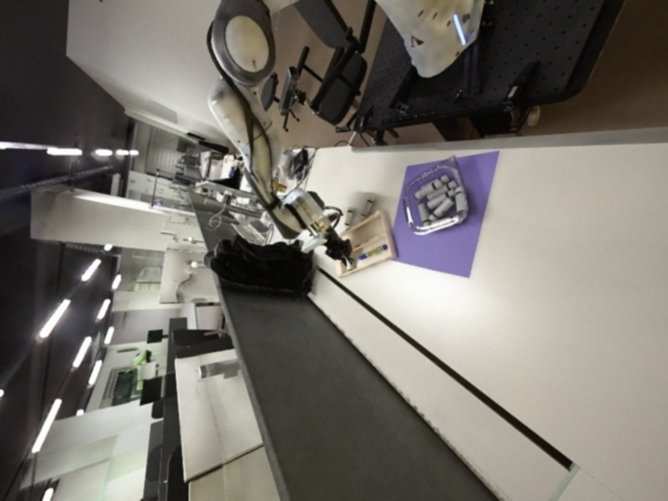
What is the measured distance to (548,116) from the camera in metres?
0.981

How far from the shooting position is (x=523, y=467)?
41.5 cm

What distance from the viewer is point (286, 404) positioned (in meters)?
0.494

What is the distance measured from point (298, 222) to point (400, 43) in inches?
30.59

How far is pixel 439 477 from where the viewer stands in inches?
17.43

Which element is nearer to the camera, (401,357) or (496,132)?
(401,357)

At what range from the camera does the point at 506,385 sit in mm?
448

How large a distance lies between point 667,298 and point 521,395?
0.930ft

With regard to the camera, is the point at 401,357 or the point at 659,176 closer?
the point at 659,176

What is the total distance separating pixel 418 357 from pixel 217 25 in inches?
33.47

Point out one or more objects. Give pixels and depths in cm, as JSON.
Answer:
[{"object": "clear plastic box", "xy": [450, 199], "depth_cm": 52.2}, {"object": "black bag", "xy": [270, 269], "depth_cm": 92.3}, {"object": "light wooden divided tray", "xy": [364, 232], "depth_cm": 82.1}]

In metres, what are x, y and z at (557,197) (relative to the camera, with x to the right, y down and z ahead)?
(0.464, -0.111, 0.423)

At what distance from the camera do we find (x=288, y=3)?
39.3 centimetres

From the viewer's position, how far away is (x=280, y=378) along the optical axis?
55.5 cm

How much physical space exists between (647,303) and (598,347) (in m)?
0.099

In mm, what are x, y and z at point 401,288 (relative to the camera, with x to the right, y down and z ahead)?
(221, 124, 670)

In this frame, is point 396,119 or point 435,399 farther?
point 396,119

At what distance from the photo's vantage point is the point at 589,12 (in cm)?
40.6
